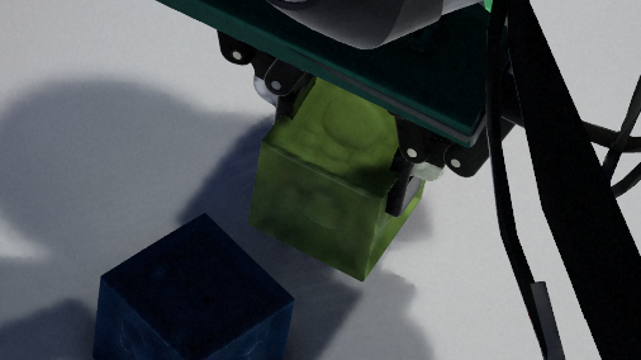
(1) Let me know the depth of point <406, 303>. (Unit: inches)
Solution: About 46.0 inches
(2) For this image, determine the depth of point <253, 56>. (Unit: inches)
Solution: About 43.1 inches
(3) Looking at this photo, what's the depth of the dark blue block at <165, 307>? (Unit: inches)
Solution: About 42.8 inches
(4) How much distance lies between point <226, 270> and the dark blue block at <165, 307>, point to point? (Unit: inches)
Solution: About 1.2 inches
